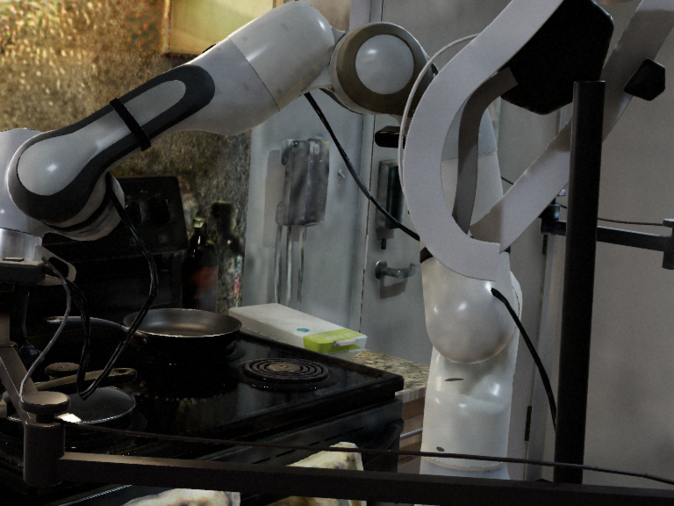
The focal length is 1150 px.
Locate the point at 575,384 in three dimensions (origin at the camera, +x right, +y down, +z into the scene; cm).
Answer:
(20.3, 11.2, 97.8)

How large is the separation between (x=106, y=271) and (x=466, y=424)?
1.04 meters

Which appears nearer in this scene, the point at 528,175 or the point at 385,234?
the point at 528,175

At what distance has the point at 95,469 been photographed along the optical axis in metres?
0.97

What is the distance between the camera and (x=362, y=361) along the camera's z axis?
7.574ft

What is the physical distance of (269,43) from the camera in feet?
4.45

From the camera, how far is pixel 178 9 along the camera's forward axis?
2304 millimetres

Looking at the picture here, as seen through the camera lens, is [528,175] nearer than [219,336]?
Yes

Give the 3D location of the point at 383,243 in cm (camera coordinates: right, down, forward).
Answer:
(12.4, -2.4, 304.0)

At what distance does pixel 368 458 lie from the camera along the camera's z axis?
186.1 cm

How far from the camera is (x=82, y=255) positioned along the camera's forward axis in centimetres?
211.9

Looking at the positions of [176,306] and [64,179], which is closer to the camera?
[64,179]

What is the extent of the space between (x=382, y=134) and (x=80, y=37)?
0.63 m

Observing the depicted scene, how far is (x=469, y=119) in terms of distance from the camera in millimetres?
960

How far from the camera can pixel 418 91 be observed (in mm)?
1340

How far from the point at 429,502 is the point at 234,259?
1.65 metres

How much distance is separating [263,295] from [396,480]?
5.858ft
